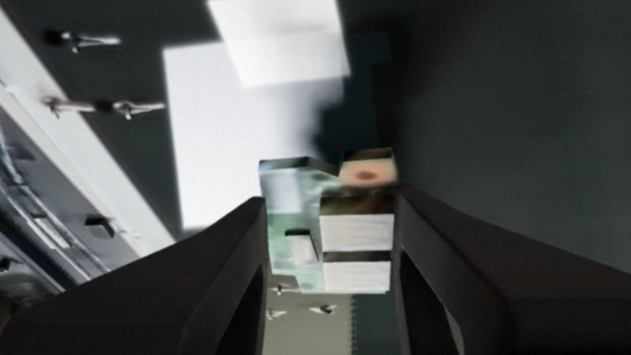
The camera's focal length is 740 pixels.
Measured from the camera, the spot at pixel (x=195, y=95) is 0.149 meters away.
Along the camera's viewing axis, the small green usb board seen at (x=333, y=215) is 0.141 meters out.
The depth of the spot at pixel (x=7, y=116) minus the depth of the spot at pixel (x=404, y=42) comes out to 0.034 meters.
